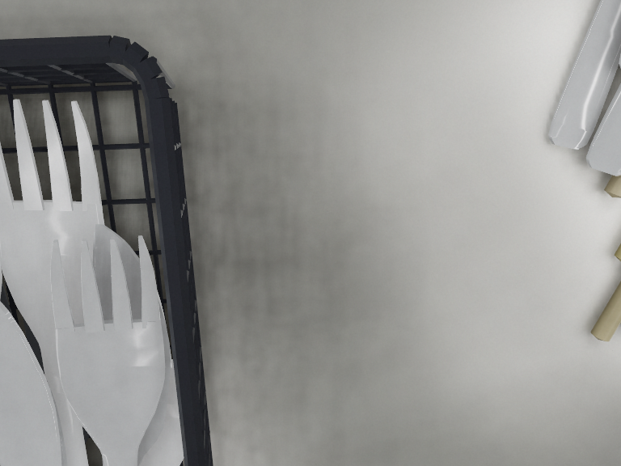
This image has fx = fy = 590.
How far back from the lens is the surface at (x=69, y=146)?
[a] 5.8 inches
[b] 2.8 inches

[a] 5.8 inches

Distance from camera: which is greater, the surface at (x=118, y=319) or the surface at (x=598, y=335)?
[a] the surface at (x=118, y=319)
[b] the surface at (x=598, y=335)

[b] the surface at (x=598, y=335)

What depth would a depth sensor at the camera report for the surface at (x=139, y=429)?
[a] 10.3 inches
[b] 6.2 inches

[b] 6.2 inches

distance from camera to the surface at (x=595, y=51)?
[a] 5.9 inches
[b] 8.3 inches

[a] 5.9 inches

How far back from the lens is the surface at (x=86, y=133)?
[a] 5.3 inches
[b] 1.6 inches
[c] 2.9 inches
[d] 9.7 inches

[a] 5.3 inches

Tell me how far it is between the surface at (x=598, y=335) and the surface at (x=86, y=133).
[a] 5.8 inches
[b] 10.6 inches

[a] 5.8 inches

Along the viewing direction, how far away is the surface at (x=54, y=417)?
[a] 53.5 inches
[b] 25.7 inches
[c] 5.9 inches
[d] 12.3 inches

[c] 5.9 inches

